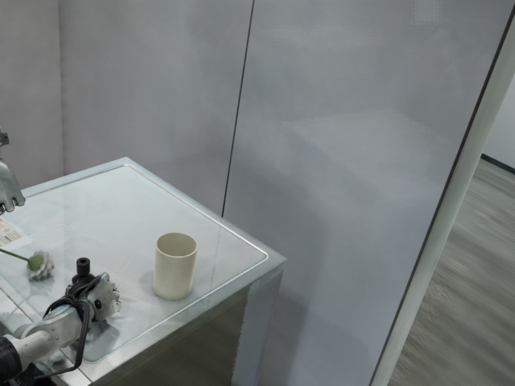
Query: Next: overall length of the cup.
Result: About 5.3 inches
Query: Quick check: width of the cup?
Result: About 3.1 inches
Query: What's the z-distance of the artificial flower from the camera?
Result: About 41.8 inches
